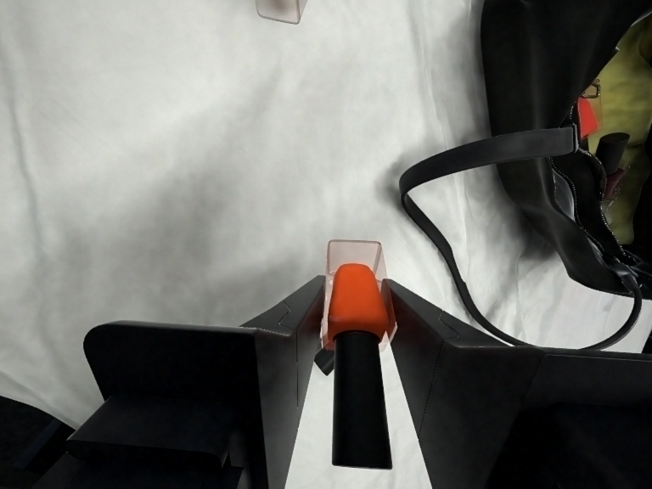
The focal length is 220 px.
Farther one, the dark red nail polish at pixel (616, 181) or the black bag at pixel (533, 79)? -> the dark red nail polish
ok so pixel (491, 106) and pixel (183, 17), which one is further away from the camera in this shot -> pixel (491, 106)
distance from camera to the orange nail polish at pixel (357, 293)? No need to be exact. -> roughly 9 centimeters
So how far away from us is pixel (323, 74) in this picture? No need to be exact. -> roughly 15 centimeters
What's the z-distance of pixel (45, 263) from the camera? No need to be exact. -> roughly 11 centimeters
